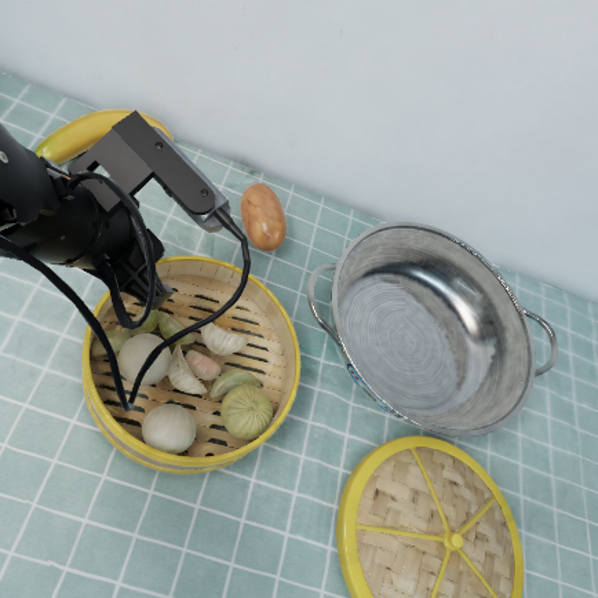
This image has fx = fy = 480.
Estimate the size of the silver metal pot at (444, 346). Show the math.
Actual span ≈ 27.4 cm
Edge pixels: (348, 245), (513, 418)
Apparent span = √((513 - 348)² + (418 - 245)²) = 239 px
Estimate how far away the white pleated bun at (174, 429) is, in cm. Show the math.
Actual span ≈ 4.9 cm
Edge pixels: (144, 419), (195, 436)
Apparent span = √((195 - 144)² + (436 - 419)²) = 54 px
Depth = focal length · actual span / apparent span = 480 · 4.9 / 54 = 43.6 cm
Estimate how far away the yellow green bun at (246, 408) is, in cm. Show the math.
Actual span ≈ 5.2 cm
Edge pixels: (246, 385), (246, 439)
Apparent span = 439 - 385 = 54 px
Depth = focal length · actual span / apparent span = 480 · 5.2 / 54 = 46.2 cm
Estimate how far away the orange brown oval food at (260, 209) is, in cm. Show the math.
Actual span ≈ 9.0 cm
Edge pixels: (252, 184), (274, 250)
Apparent span = √((274 - 252)² + (250 - 184)²) = 70 px
Depth = focal length · actual span / apparent span = 480 · 9.0 / 70 = 61.7 cm
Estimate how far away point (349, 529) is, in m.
0.490
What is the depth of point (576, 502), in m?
0.611
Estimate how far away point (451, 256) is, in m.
0.667
